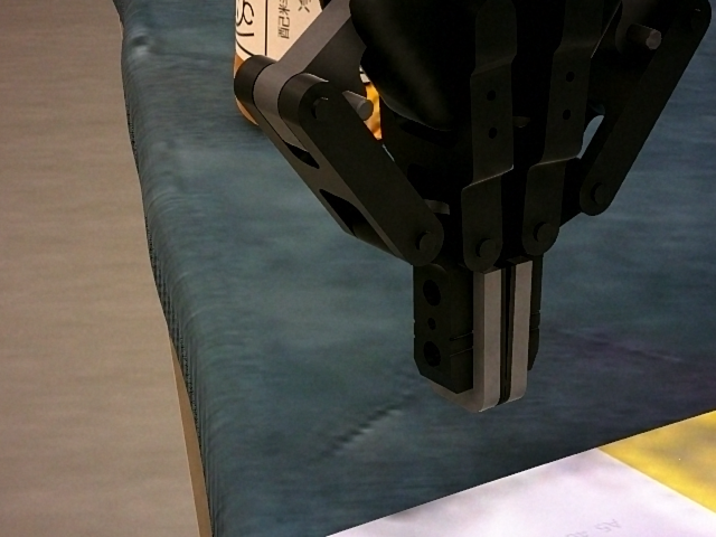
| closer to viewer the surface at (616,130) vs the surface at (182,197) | surface at (616,130) |
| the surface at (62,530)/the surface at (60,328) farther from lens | surface at (60,328) |
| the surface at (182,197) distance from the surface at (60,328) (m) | 1.64 |
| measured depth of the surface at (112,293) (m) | 2.47 |
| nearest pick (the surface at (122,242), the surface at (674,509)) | surface at (674,509) |
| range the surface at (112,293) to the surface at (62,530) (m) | 0.46 |
